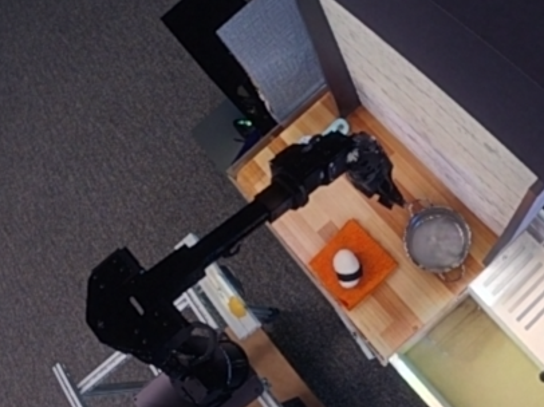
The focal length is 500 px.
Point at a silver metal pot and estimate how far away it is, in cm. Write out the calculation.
Pixel: (429, 237)
Endpoints: (404, 233), (470, 247)
Apparent size = √((470 - 404)² + (247 - 233)²) = 67 px
Real size ≈ 9.7 cm
Depth = focal length × real size / apparent size = 500 × 9.7 / 67 = 72.4 cm
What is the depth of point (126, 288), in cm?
41.9
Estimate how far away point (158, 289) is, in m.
0.411
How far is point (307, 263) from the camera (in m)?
0.755
